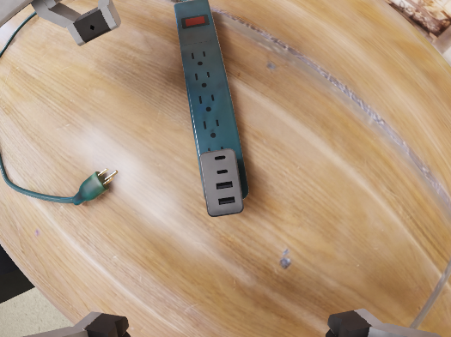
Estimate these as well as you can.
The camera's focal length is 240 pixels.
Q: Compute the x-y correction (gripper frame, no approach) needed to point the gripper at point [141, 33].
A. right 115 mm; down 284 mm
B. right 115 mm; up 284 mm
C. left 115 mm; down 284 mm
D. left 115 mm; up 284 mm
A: D
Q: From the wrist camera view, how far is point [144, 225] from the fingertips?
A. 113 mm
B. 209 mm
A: B
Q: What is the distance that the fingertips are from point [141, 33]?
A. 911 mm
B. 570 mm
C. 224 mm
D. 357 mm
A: D
